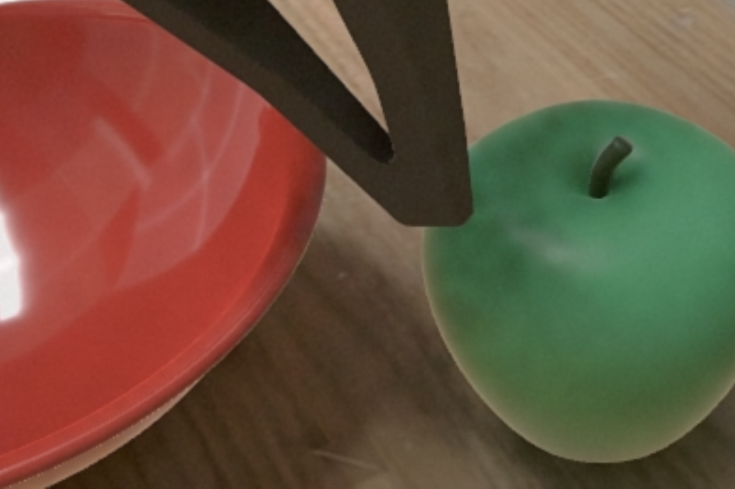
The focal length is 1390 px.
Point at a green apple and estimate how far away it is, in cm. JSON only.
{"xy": [610, 351], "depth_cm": 24.0}
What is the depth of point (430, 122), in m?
0.204
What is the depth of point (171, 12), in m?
0.212
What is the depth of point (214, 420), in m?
0.304
